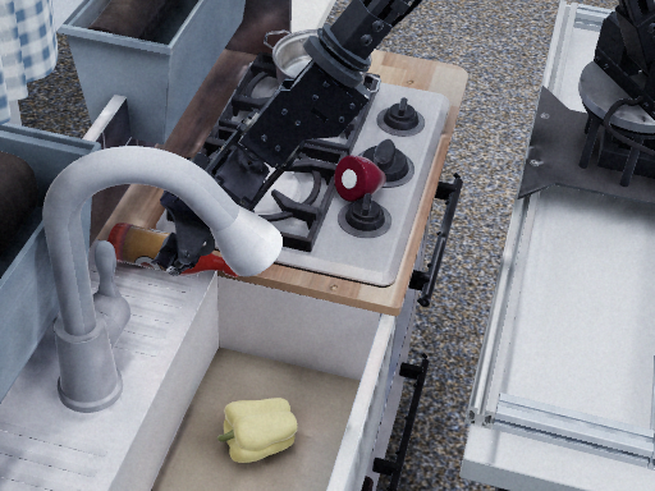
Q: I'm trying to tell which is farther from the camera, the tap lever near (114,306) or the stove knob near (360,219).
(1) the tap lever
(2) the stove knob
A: 2
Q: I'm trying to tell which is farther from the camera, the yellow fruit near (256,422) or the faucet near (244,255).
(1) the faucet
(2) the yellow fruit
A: 2
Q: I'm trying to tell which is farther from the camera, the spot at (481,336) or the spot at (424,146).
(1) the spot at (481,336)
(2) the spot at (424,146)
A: 1
